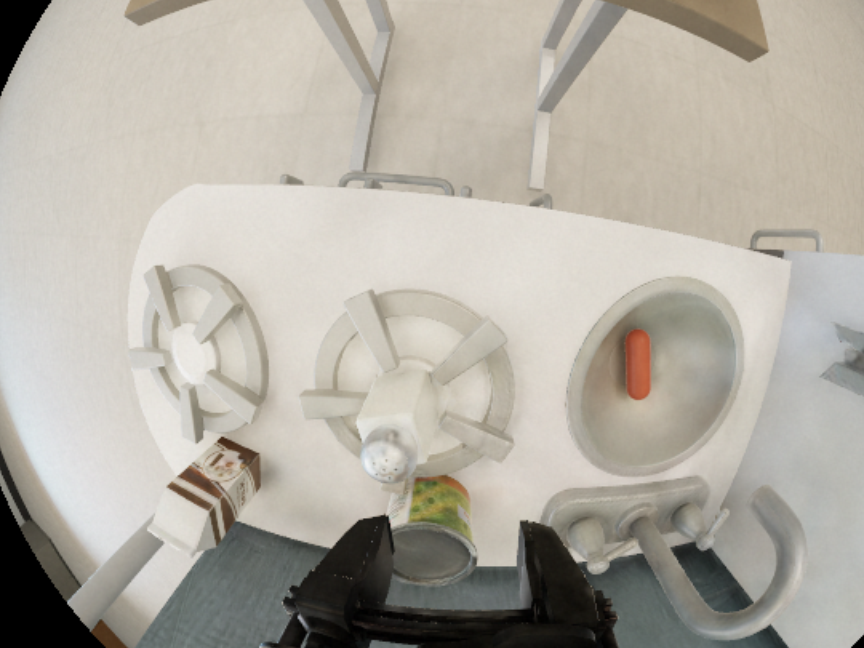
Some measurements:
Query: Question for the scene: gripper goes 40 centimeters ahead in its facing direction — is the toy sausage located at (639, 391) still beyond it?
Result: No.
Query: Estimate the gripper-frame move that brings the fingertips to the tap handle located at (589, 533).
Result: 9.0 centimeters to the right, 8.8 centimeters down, 9.1 centimeters forward.
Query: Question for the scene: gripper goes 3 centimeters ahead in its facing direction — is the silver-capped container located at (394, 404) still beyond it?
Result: Yes.
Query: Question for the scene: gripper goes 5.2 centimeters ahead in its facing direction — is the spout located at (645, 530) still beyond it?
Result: Yes.
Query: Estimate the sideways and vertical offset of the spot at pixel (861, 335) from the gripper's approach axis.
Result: 27.3 centimeters to the right, 6.3 centimeters up.
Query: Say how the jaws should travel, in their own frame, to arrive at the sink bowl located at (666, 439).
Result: 17.2 centimeters to the right, 4.2 centimeters down, 14.5 centimeters forward.
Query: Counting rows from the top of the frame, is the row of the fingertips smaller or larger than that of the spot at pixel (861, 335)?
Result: Larger.
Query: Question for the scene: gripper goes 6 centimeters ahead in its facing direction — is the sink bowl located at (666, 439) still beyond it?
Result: Yes.
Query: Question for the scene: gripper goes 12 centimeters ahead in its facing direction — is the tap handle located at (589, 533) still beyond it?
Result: No.
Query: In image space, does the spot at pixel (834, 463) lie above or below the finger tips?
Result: Above.
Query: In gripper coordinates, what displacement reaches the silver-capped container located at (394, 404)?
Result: 3.2 centimeters to the left, 3.7 centimeters up, 5.4 centimeters forward.
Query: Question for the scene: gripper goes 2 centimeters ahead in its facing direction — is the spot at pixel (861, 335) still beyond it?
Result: Yes.
